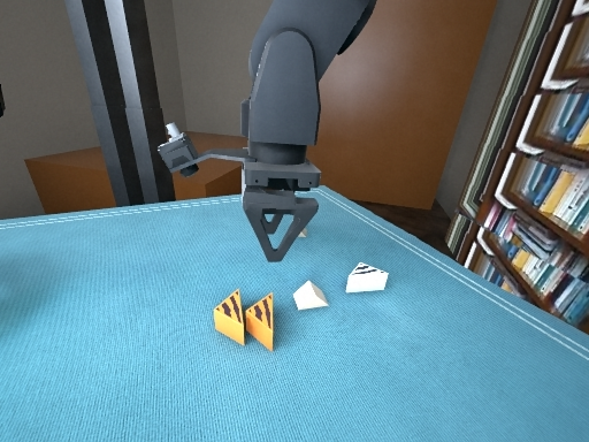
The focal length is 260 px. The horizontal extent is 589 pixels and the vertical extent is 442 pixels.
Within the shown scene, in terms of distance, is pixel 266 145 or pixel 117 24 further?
pixel 117 24

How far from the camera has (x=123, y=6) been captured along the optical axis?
52.7 cm

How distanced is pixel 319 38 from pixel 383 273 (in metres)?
0.28

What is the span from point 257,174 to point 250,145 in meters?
0.04

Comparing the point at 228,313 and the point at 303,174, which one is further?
the point at 228,313

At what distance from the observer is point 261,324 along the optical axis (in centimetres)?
26.1

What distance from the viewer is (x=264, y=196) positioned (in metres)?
0.21

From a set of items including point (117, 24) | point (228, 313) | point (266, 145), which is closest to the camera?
point (266, 145)

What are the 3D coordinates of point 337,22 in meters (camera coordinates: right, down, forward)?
(0.032, -0.148, 0.192)

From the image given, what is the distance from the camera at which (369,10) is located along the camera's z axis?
0.20 metres

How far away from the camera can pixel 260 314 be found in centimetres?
27.1

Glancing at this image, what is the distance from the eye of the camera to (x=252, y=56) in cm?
19.1

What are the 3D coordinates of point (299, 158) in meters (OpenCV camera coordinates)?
(0.005, -0.058, 0.237)

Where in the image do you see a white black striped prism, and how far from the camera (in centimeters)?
[362,276], 34.4 centimeters

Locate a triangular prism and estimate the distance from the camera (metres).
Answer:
(311, 299), 0.315 metres

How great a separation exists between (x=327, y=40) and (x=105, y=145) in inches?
27.46

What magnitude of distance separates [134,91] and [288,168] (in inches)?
22.95

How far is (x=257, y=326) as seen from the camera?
0.880 ft

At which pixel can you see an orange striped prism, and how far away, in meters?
(228, 309), 0.275 meters

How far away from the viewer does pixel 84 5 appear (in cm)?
54.1
